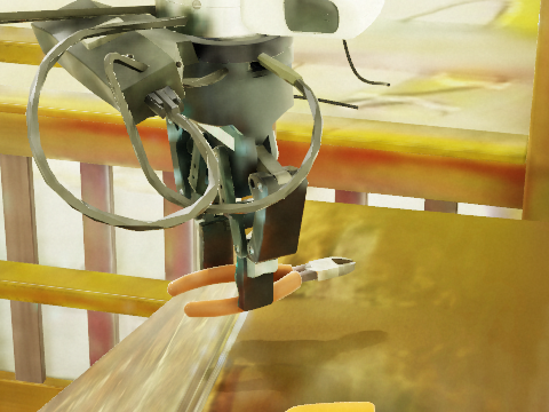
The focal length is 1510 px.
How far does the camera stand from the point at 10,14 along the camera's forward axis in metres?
0.856

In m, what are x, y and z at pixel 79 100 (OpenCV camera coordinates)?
(-0.225, -0.122, 1.733)

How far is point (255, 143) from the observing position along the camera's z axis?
876mm

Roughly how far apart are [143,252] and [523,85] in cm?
60.8

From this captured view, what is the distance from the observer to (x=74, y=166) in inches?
72.10

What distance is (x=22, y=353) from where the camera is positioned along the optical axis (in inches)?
73.99

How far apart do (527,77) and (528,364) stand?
3.964 ft

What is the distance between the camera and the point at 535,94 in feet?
5.188

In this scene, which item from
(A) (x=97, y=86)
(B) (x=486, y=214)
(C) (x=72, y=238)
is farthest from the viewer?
(C) (x=72, y=238)

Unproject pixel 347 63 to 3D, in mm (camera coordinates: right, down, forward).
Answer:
(103, -203, 2147)

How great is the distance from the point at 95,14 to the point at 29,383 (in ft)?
3.621

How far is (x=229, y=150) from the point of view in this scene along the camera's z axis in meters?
0.889

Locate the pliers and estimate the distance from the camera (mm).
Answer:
[319,269], 969 mm

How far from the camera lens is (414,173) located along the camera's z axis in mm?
1653

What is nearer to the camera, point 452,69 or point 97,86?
point 97,86

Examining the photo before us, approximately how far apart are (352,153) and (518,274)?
61.9 centimetres

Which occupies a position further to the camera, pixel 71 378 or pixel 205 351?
pixel 71 378

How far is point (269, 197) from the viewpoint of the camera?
0.745 m
